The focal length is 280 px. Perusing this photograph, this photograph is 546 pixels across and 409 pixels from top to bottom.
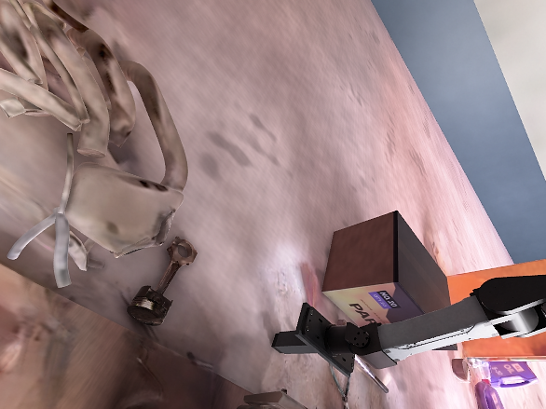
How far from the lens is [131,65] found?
1.916 ft

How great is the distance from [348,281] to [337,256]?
144mm

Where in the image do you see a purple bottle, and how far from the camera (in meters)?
[493, 402], 1.665 meters

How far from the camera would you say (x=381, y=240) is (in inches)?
38.35

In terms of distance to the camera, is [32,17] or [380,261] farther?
[380,261]

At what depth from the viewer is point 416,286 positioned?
0.899 m

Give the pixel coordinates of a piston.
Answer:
(154, 307)

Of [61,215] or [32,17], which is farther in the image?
[32,17]

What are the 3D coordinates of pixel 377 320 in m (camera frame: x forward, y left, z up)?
(1.012, -0.387, -0.428)

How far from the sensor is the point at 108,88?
0.520m

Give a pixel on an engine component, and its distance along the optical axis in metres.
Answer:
(128, 220), 0.450 metres

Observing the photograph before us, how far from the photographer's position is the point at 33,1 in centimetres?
51.3

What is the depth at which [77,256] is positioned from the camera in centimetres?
46.8

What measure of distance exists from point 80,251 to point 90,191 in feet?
0.368

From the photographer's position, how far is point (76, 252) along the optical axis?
465 mm

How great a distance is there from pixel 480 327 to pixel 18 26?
2.968 feet

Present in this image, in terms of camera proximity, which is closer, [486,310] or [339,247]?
[486,310]

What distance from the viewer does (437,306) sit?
0.976 metres

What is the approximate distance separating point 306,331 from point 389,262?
0.414 metres

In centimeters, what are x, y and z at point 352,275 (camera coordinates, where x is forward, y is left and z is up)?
(95.4, -27.6, -24.4)
